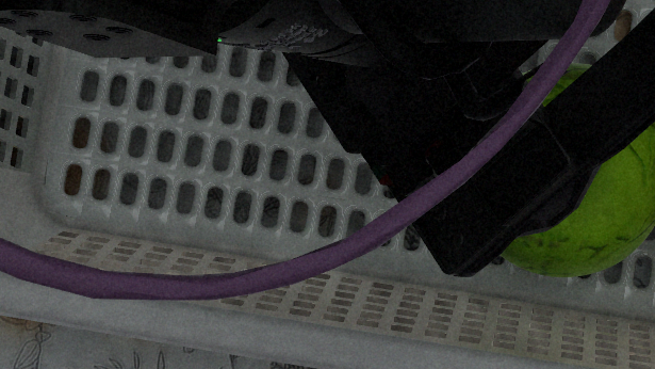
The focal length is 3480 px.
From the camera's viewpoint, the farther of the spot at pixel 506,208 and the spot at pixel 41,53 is the spot at pixel 41,53.
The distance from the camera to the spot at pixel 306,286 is 110.9 cm.
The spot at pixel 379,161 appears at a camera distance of 94.0 cm.
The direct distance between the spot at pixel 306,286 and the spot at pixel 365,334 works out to 6.8 cm.
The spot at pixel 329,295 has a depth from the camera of 109.8 cm.
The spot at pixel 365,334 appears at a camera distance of 104.5 cm.
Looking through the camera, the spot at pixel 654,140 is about 109.4 cm away.
